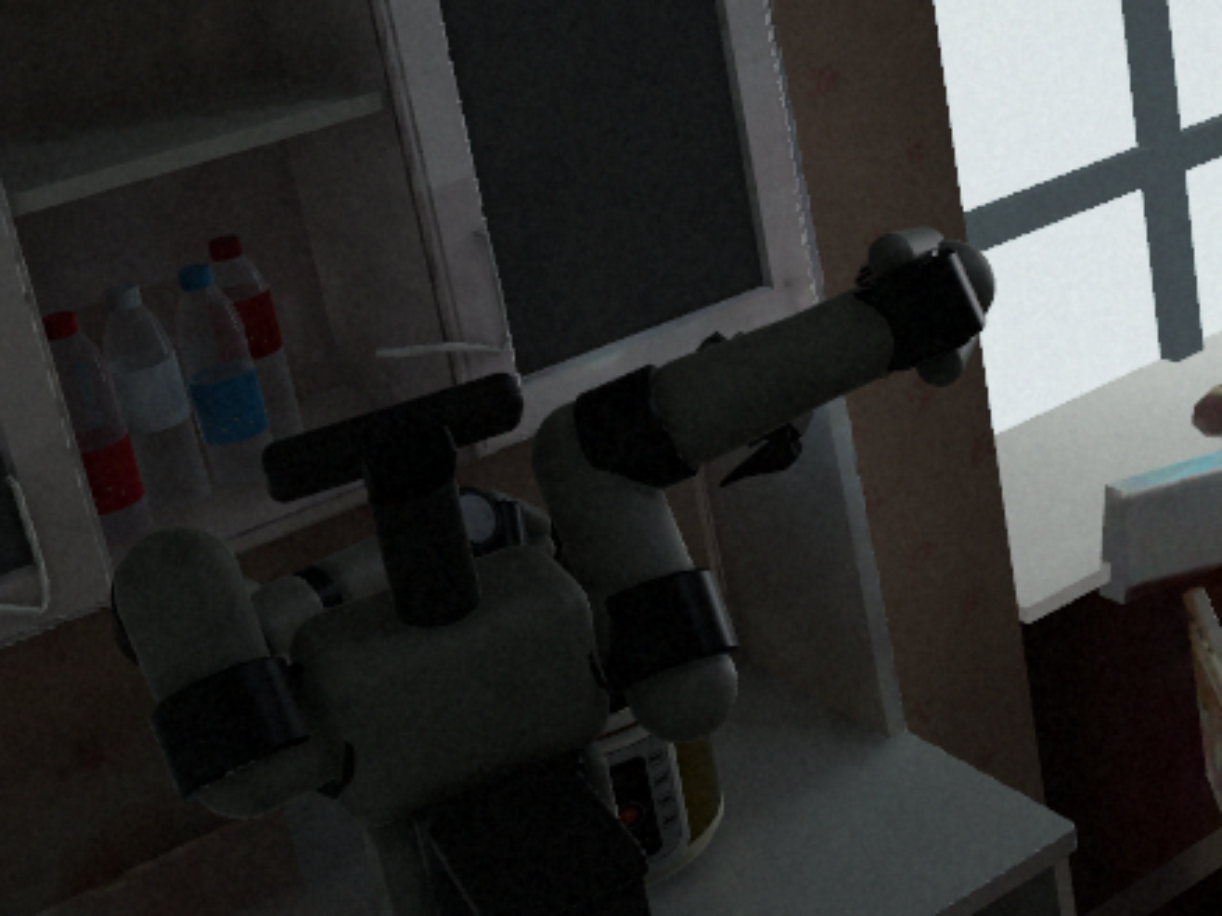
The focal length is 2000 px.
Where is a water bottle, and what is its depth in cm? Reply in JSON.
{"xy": [204, 341], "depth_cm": 182.3}
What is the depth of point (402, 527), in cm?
131.6
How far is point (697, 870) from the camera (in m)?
2.056
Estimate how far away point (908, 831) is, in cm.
205.8
